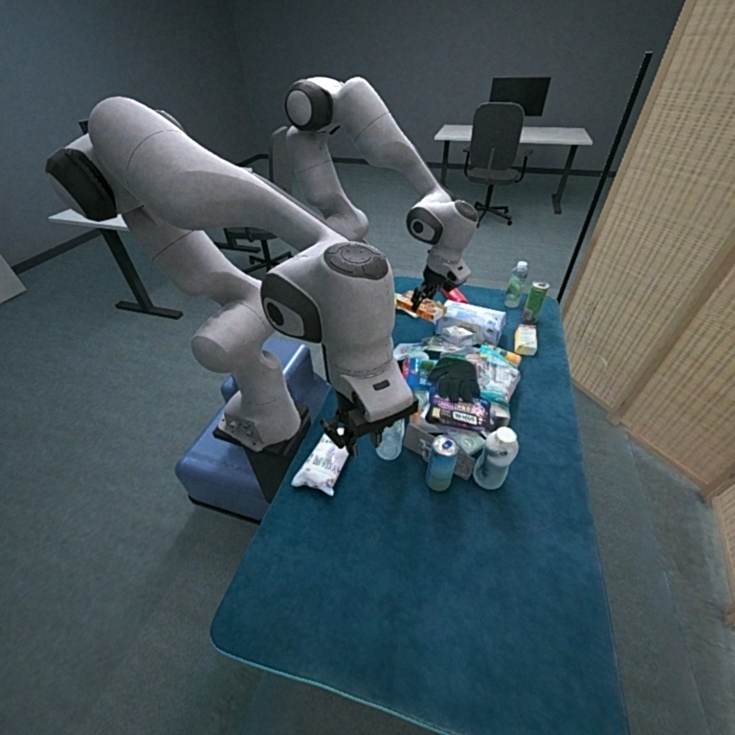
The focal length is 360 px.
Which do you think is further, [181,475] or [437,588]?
[181,475]

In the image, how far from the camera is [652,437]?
1.768 m

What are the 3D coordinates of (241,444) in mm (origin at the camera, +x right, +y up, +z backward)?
(-333, -204, -960)

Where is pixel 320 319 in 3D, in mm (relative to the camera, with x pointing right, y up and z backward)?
(-55, 56, -418)

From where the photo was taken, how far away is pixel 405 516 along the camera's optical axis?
81.5 centimetres

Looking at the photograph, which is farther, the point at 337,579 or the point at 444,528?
the point at 444,528

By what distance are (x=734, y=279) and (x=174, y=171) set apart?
5.851 feet

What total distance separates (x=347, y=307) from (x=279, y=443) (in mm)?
653

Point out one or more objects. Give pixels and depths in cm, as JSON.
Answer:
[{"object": "teal plastic package", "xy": [501, 380], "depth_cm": 102.2}, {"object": "white bottle", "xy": [494, 460], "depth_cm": 78.0}, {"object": "black glove", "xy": [455, 380], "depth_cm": 96.4}]

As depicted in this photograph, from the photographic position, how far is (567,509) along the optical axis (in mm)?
818

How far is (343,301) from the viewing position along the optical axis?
0.380 metres

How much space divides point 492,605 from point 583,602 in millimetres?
172

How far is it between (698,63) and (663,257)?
25.30 inches

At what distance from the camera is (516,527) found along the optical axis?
2.593 ft

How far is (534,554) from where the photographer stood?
0.749 m

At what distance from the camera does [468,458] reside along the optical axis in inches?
32.78

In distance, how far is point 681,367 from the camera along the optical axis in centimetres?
155.1

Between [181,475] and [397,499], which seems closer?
[397,499]
